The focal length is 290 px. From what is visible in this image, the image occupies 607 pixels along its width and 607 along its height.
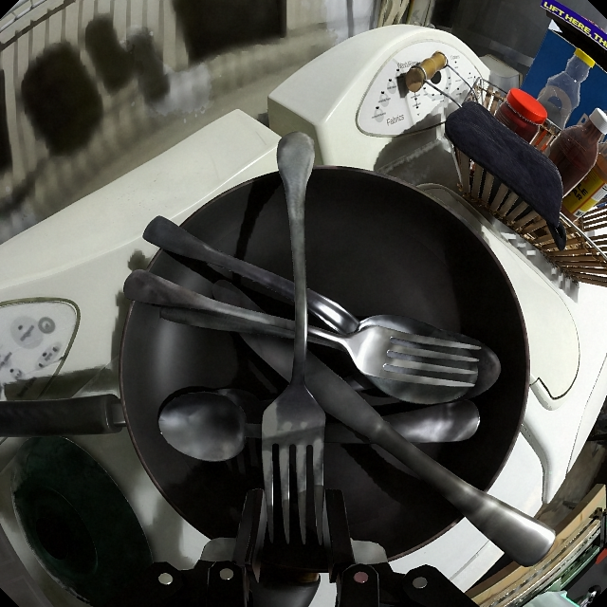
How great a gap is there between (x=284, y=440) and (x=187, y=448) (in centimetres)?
5.6

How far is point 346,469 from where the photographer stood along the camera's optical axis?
12.8 centimetres

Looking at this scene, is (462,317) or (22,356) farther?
(22,356)

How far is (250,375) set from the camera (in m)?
0.147

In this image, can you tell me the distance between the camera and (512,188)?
20.7 centimetres

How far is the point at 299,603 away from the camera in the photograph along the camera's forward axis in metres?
0.082

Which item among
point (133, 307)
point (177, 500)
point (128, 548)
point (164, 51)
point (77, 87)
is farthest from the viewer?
point (164, 51)

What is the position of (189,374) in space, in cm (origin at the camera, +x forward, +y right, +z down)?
(14.9, -6.4, 4.0)

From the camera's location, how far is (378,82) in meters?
0.255

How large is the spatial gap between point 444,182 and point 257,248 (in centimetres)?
29.9

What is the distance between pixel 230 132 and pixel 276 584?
0.364m

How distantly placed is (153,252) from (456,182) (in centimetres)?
37.8

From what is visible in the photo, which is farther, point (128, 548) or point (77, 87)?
point (77, 87)

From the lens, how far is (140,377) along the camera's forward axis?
0.133 metres

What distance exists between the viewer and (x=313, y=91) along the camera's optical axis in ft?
0.841

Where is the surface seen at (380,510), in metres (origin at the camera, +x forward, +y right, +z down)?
(0.113, 0.039, 0.103)

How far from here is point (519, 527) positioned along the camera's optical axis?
7.0cm
